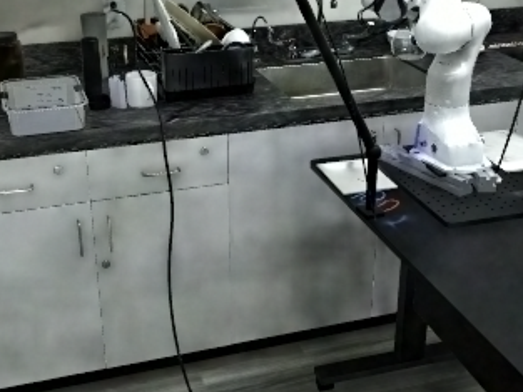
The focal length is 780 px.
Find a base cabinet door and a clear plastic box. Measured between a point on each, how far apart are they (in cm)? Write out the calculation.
Base cabinet door: at (7, 339), depth ~ 223.4 cm
Clear plastic box: at (50, 102), depth ~ 206.4 cm
Gap across the image ~ 68.3 cm
Depth gap = 223.4 - 206.4 = 17.0 cm
Distance = sqrt(gap across the image**2 + depth gap**2) = sqrt(68.3**2 + 17.0**2) = 70.4 cm
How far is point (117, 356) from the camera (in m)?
2.366
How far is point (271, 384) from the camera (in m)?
2.453
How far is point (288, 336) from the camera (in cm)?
263.7
